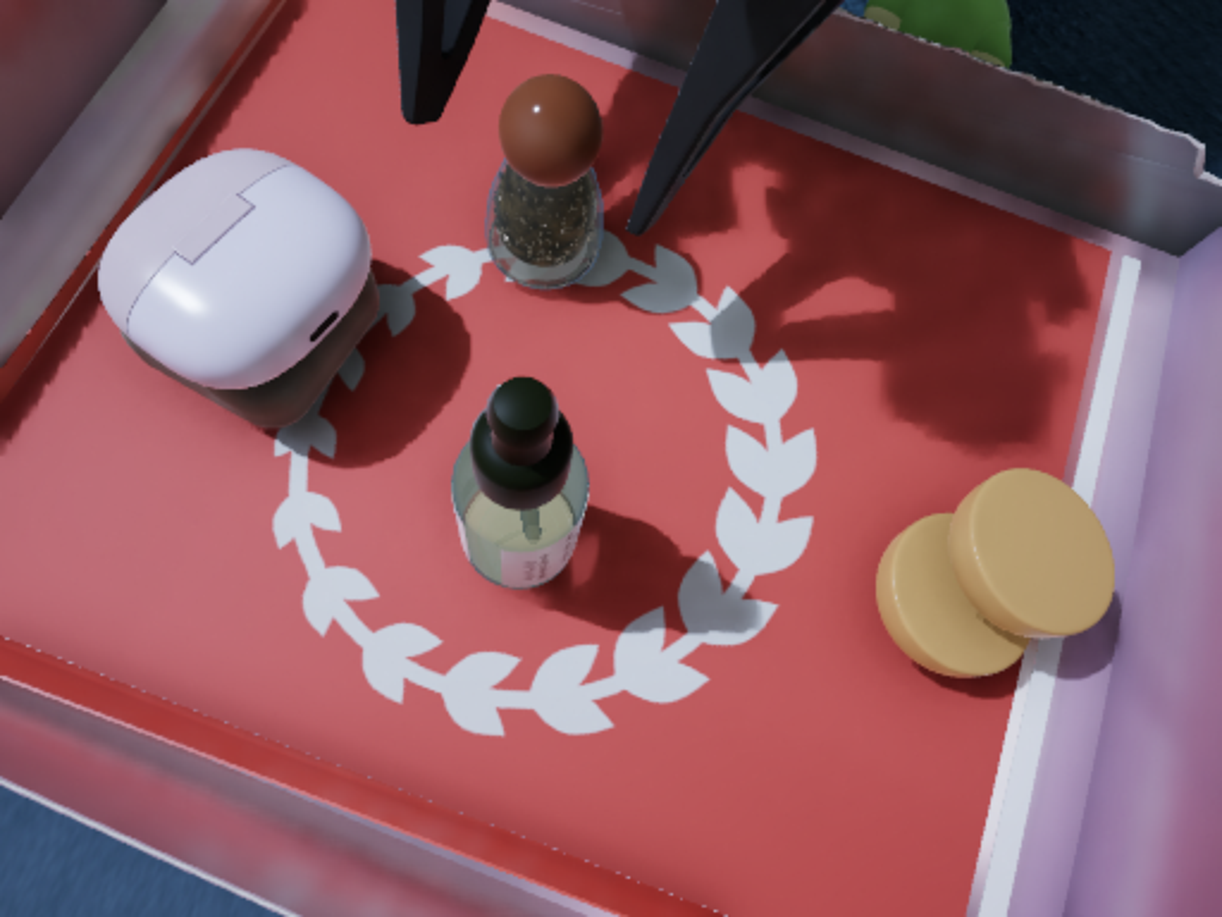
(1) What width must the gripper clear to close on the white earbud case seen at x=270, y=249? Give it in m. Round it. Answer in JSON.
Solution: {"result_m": 0.05}
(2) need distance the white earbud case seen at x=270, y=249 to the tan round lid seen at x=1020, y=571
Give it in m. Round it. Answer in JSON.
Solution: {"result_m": 0.17}
